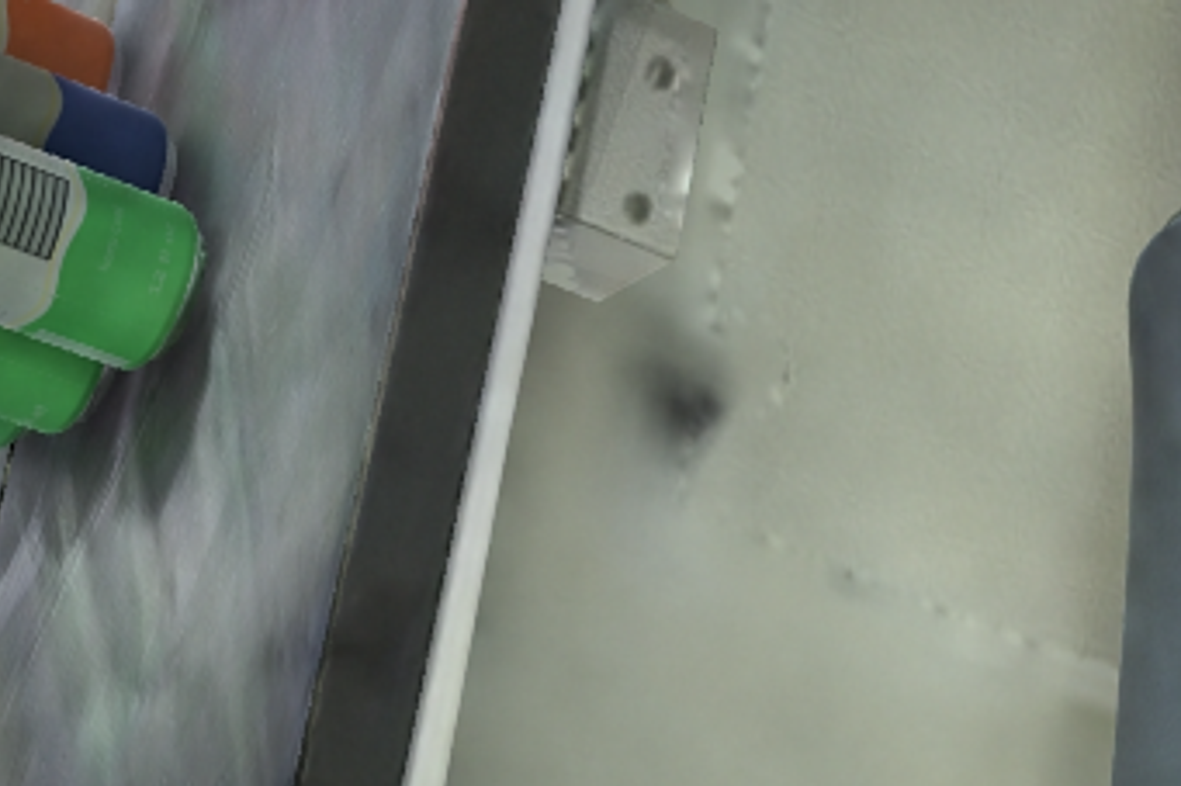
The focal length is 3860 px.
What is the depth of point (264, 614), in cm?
128.8
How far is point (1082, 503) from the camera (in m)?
1.892
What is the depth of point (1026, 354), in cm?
188.8
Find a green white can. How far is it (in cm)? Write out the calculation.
Position in the image: (116, 296)
Edge pixels: (35, 339), (98, 173)
Apparent size = sqrt((98 - 35)^2 + (339 - 173)^2) = 178 px
Actual size ≈ 6.6 cm
Depth = focal length * actual size / apparent size = 3860 * 6.6 / 178 = 143.1 cm
